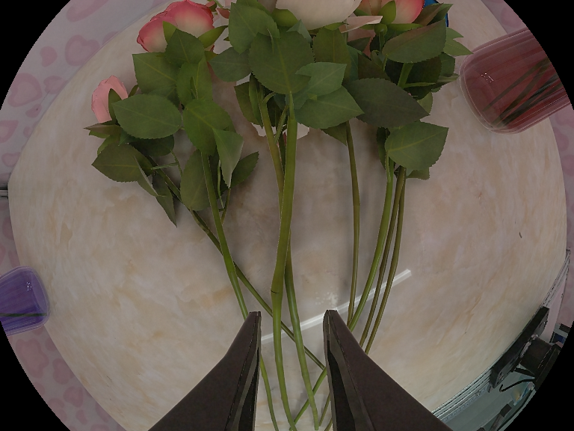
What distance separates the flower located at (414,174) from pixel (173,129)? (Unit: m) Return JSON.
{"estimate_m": 0.173}

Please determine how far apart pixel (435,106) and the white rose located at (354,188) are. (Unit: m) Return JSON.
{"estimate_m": 0.134}

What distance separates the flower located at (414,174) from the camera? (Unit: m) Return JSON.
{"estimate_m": 0.142}

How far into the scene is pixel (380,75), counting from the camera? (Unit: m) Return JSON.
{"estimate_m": 0.100}

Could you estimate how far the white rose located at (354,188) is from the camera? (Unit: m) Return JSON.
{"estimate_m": 0.128}

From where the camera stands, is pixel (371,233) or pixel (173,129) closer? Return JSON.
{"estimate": "pixel (173,129)"}

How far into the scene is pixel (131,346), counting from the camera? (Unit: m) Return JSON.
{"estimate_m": 0.162}

